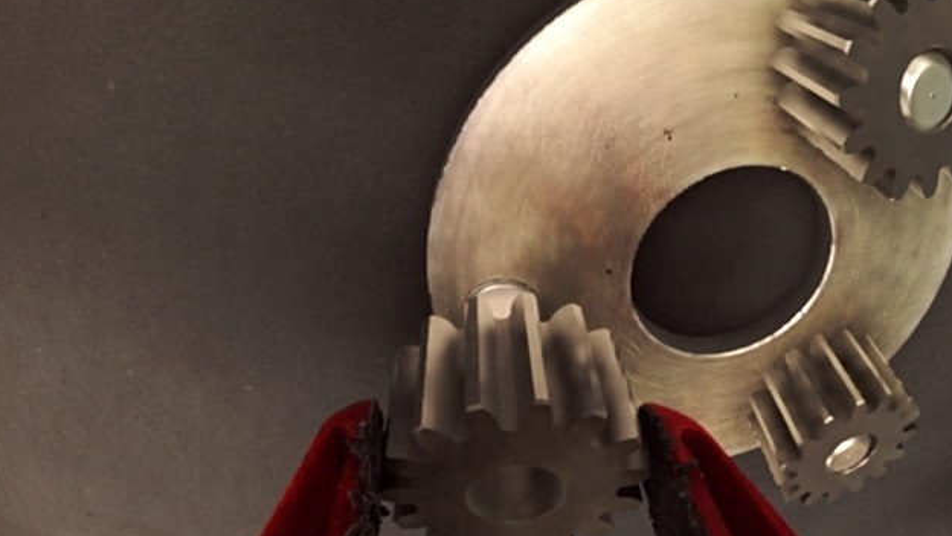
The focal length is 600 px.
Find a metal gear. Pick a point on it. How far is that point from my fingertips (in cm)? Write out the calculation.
Where the fingertips would meet: at (509, 436), depth: about 10.0 cm
Metal gear: at (531, 458), depth: about 8.1 cm
Forward = object depth - fingertip depth = 8.1 - 10.0 = -1.9 cm
Right of the fingertips: about 0.2 cm
Down from the fingertips: about -0.2 cm
Total distance = sqrt(forward^2 + right^2 + down^2) = sqrt((-1.9)^2 + 0.2^2 + (-0.2)^2) = 1.9 cm
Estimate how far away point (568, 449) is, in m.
0.080
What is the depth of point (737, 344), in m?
0.140
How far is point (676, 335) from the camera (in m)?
0.144
